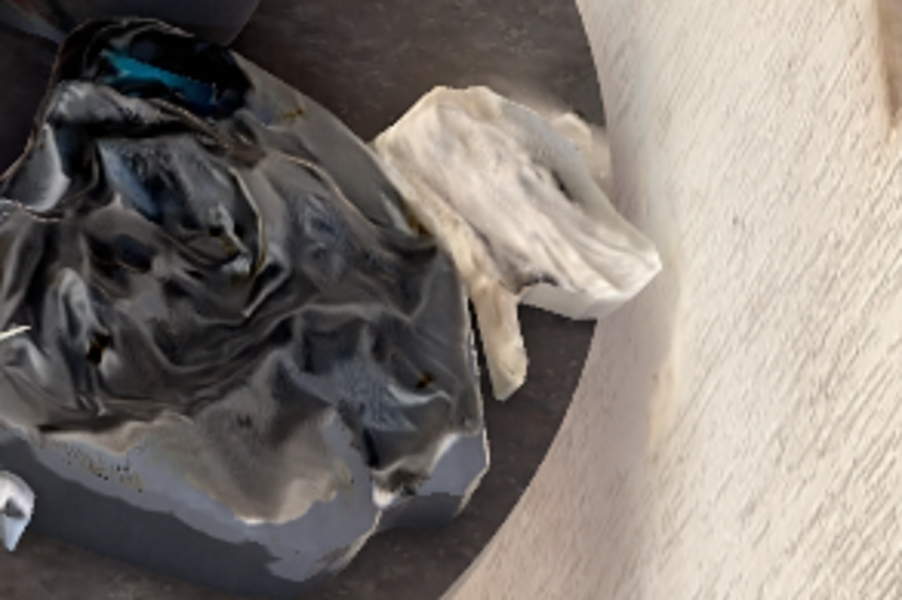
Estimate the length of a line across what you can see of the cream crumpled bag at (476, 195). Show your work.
Actual span: about 15.7 cm
Edge pixels: (411, 111), (574, 319)
Span in the image = sqrt((574 - 411)^2 + (319 - 111)^2) = 264 px
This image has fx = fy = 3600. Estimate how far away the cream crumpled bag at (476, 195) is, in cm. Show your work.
Depth = focal length * actual span / span in the image = 3600 * 15.7 / 264 = 214.1 cm
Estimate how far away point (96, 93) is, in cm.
201.7
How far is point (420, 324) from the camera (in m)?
2.022
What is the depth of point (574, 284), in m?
2.096
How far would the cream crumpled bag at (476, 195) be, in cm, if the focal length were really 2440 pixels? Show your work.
Depth = focal length * actual span / span in the image = 2440 * 15.7 / 264 = 145.1 cm
